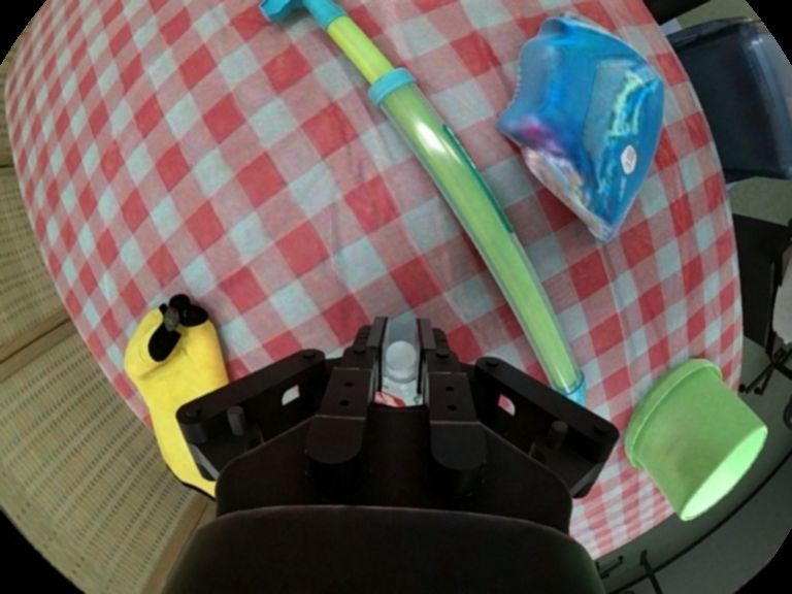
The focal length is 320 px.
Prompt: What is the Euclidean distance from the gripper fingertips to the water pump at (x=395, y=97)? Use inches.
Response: about 5.3 inches

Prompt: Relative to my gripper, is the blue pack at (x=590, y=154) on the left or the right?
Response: right

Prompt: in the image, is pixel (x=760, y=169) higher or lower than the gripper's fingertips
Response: higher

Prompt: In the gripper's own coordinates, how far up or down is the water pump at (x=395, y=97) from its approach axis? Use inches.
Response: up 5.1 inches

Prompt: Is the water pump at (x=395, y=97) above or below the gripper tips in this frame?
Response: above

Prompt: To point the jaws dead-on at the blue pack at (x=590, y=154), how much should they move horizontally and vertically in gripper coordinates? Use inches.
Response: right 4.2 inches, up 4.0 inches

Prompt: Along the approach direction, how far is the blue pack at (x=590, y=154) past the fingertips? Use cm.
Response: about 2.3 centimetres

